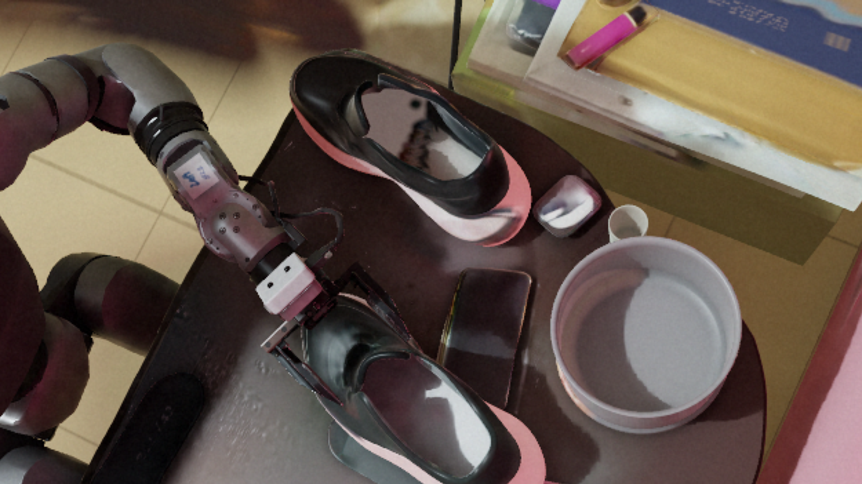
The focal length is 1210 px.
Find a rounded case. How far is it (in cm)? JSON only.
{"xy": [577, 204], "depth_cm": 122.6}
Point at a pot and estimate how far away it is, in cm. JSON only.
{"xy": [646, 363], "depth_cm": 120.2}
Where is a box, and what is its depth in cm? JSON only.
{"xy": [750, 87], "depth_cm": 155.9}
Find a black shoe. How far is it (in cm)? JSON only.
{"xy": [468, 203], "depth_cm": 116.4}
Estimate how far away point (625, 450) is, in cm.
119.0
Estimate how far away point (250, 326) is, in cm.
126.7
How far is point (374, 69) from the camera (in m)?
1.252
